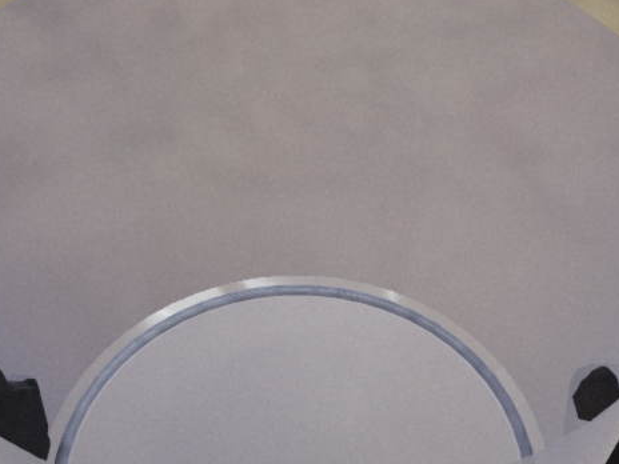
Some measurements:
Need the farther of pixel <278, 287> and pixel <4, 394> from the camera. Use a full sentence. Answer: Depth comparison of pixel <278, 287> and pixel <4, 394>: the farther is pixel <278, 287>.
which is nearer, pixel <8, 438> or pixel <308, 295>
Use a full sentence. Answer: Measured from the camera, the closer of pixel <8, 438> and pixel <308, 295> is pixel <8, 438>.
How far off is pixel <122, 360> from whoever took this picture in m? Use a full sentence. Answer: Measured from the camera, pixel <122, 360> is 0.115 m away.
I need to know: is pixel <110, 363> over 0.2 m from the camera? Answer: no
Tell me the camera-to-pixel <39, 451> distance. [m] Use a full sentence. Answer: Pixel <39, 451> appears at a camera distance of 0.103 m.
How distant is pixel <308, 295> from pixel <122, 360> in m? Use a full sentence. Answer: Going straight from pixel <122, 360> to pixel <308, 295> covers 0.024 m.
